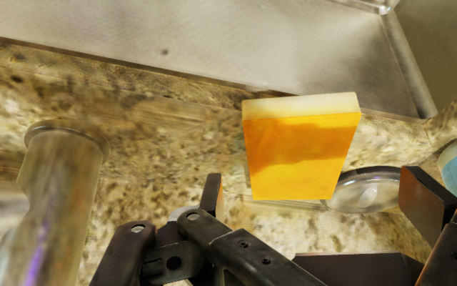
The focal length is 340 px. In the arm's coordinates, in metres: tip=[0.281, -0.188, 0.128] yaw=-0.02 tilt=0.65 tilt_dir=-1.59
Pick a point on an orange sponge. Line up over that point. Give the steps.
Orange sponge: pixel (285, 132)
Spot straight below the gripper: above the picture
Error right in the picture ~ -0.006 m
Error up in the picture ~ -0.017 m
Picture right, in the arm's axes = (cos(yaw), sin(yaw)) = (cos(-0.02), sin(-0.02)) = (1.000, -0.020)
Picture up, in the arm's axes = (-sin(yaw), cos(yaw)) = (0.020, 1.000)
Move = error right * picture right + error up * picture up = -0.006 * (1.000, -0.020) + (-0.017) * (0.020, 1.000) = (-0.006, -0.017) m
New position = tip + move = (0.281, -0.188) + (-0.006, -0.017) = (0.275, -0.205) m
Length of the move = sqrt((-0.006)**2 + (-0.017)**2) = 0.018 m
Already lined up (within 0.02 m)? 0.018 < 0.02, so yes
